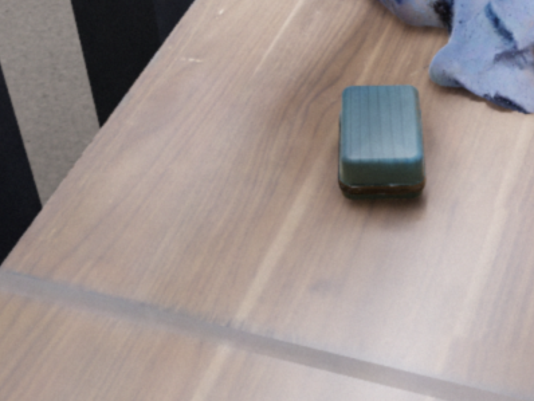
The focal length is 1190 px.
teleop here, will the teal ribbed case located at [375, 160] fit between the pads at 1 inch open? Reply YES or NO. NO
